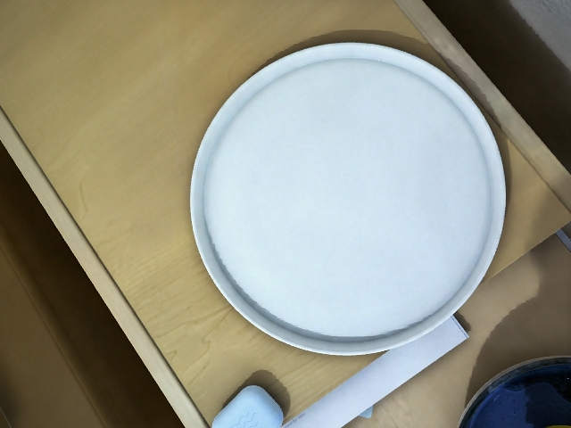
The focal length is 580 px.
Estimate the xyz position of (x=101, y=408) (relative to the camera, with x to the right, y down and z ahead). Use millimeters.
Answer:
(-183, 194, 575)

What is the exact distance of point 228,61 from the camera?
535 mm

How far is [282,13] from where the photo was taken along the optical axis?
0.529m

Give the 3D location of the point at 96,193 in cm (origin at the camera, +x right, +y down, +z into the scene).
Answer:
(-18.0, -2.0, 55.0)

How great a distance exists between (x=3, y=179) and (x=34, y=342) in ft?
0.705

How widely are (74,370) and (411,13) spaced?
47.0 centimetres

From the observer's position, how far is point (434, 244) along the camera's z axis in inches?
18.88

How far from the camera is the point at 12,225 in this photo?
645 mm

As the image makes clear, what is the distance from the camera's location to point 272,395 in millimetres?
504

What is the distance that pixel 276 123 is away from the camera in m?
0.513

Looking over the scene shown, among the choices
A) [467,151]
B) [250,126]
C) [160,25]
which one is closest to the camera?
[467,151]

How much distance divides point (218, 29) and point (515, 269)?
346 mm

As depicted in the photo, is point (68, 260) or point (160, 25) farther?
point (68, 260)

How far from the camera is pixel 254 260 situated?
1.666ft

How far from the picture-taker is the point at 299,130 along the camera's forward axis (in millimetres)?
509

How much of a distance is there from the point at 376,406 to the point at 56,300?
1.160 ft

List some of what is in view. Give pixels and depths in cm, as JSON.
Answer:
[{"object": "white plate", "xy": [355, 149], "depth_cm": 49.9}]

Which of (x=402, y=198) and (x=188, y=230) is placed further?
(x=188, y=230)
